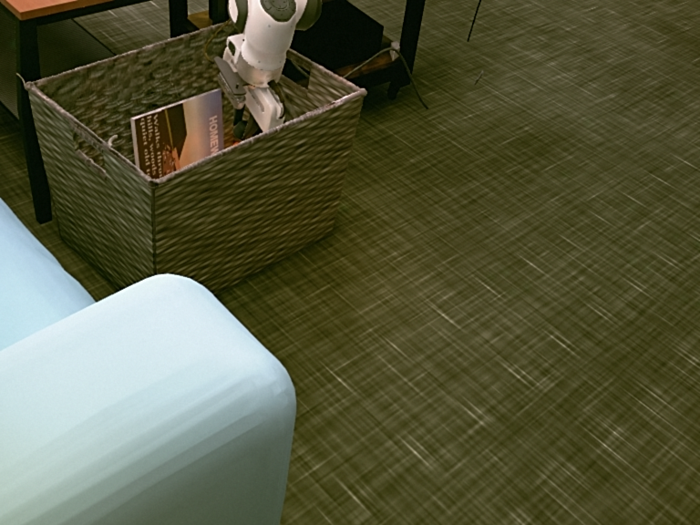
Prompt: From the camera, how far is the surface at (63, 5), in feet? A rough figure will do.
Response: roughly 5 ft

Prompt: Distance, the surface at (625, 469) to the surface at (511, 362), in feet? A rough figure will do.
Response: roughly 1 ft

Prompt: How far does the surface at (625, 469) lie from the point of view of this shot, in feet? A rough figure will do.
Response: roughly 5 ft

Prompt: please estimate depth for the surface at (695, 399)
I need it in feet. A rough figure will do.
Response: roughly 5 ft

Prompt: Tell me the depth offset from the surface at (537, 512) to the surface at (683, 115). I need it in feet. A rough figure will do.
Response: roughly 4 ft

Prompt: Would the surface at (663, 313) be more than 3.6 ft from the camera in this shot?
Response: yes

Prompt: depth from camera for the surface at (511, 362)
I need it in feet. A rough figure will do.
Response: roughly 5 ft

